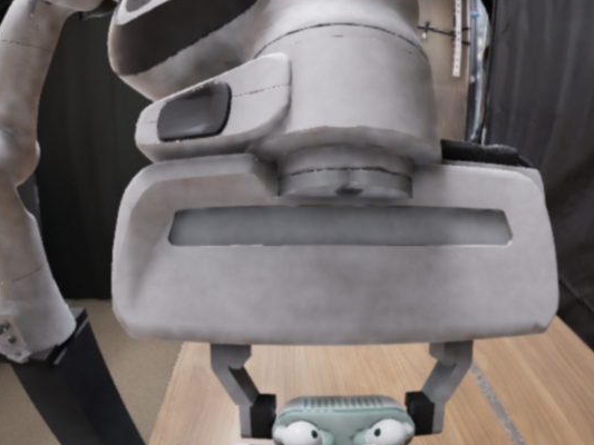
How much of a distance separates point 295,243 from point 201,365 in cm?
44.1

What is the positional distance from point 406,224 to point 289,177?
4.9cm

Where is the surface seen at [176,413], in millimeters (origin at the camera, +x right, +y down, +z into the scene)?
(-166, 250, 398)

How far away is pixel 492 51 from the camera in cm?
90.0

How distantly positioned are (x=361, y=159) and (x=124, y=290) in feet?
0.354

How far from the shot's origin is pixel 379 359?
0.495 m

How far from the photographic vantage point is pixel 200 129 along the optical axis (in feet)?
0.412

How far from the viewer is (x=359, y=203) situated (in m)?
0.133

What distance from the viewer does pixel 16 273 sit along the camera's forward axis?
1.455ft

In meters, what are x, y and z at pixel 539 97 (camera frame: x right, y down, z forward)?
(0.604, -0.338, 0.696)

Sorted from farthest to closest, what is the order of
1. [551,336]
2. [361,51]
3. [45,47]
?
1. [551,336]
2. [45,47]
3. [361,51]

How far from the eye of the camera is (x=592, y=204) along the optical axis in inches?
20.62

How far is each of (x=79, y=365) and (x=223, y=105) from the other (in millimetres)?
654

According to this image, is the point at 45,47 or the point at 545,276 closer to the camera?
the point at 545,276

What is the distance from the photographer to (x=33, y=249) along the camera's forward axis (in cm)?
47.4

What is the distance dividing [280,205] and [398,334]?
68mm

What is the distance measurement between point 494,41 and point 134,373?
2159 mm

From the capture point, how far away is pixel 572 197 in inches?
23.35

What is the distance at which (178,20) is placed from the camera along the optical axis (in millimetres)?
137

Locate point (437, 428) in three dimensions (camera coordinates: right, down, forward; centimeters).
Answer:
(6.2, 9.0, 12.5)

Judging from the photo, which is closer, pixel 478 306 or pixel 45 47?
pixel 478 306

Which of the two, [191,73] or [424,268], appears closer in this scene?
[424,268]

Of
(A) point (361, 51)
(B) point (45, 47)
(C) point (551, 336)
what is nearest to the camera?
(A) point (361, 51)
